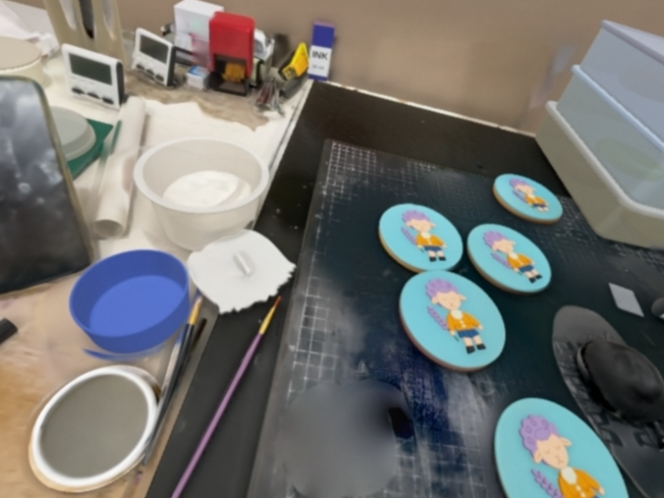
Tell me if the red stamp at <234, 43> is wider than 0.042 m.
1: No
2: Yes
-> 2
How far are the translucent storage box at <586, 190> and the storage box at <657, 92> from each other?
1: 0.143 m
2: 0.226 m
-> 1
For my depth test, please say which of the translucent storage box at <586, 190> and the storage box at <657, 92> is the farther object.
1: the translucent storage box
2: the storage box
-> 1
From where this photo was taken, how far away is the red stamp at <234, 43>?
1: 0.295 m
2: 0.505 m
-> 2
